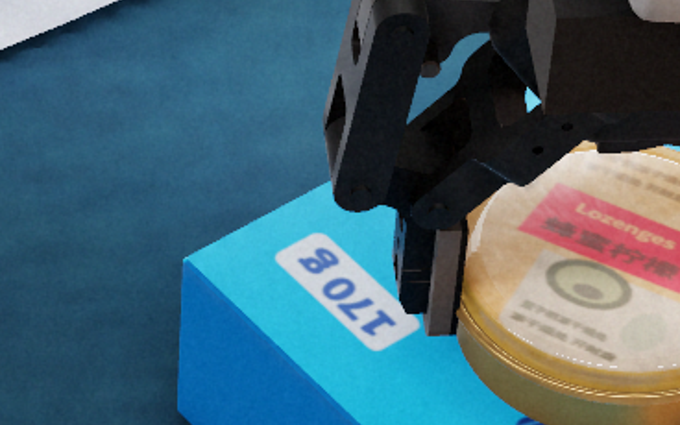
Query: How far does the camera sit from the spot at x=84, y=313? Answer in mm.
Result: About 945 mm.
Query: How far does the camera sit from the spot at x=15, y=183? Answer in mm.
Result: About 976 mm.
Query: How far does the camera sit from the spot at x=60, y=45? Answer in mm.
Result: About 1014 mm.
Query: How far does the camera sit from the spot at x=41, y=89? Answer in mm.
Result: About 1002 mm.
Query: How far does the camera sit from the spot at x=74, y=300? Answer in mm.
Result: About 948 mm.
